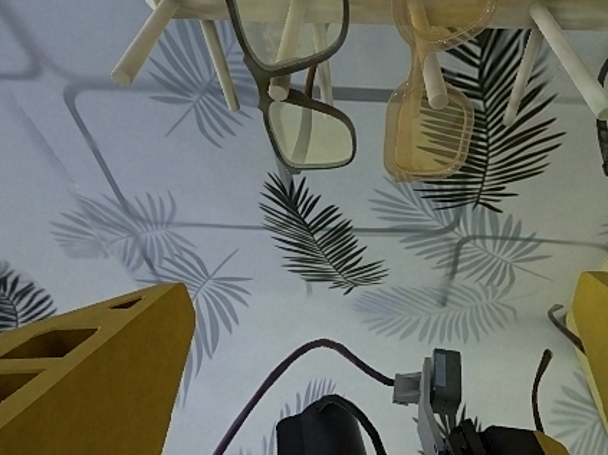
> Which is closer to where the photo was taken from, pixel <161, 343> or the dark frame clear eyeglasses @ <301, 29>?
Pixel <161, 343>.
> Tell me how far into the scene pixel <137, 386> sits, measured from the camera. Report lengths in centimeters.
About 8.8 cm.
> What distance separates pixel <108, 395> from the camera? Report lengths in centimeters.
About 8.0 cm.
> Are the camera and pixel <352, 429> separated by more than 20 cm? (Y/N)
Y.
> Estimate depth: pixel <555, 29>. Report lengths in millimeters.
About 150 mm.
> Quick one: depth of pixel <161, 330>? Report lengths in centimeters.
About 9.6 cm.
